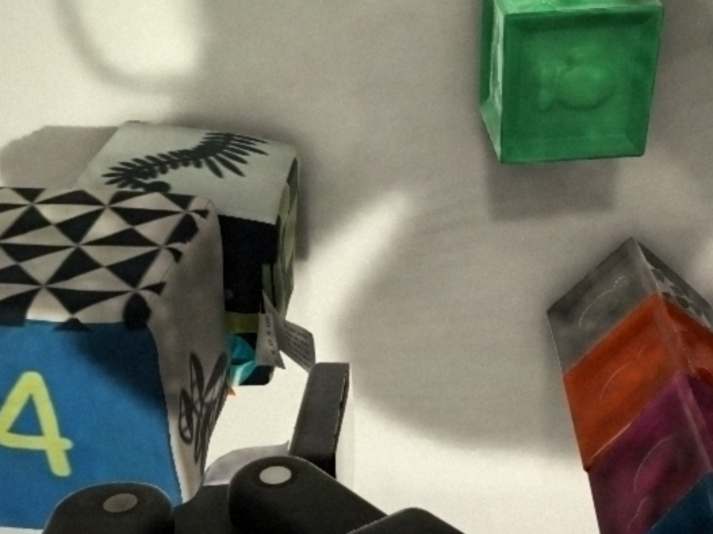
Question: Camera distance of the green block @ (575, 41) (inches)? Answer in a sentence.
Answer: The camera is separated from the green block @ (575, 41) by 11.6 inches.

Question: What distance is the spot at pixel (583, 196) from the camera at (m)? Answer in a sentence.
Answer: From the lens, the spot at pixel (583, 196) is about 0.377 meters away.

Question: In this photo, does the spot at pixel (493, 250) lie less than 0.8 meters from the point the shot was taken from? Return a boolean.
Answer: true

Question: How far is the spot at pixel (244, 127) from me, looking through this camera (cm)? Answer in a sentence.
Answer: From the lens, the spot at pixel (244, 127) is about 37.2 centimeters away.

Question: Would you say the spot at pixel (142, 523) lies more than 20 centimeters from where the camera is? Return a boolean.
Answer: false

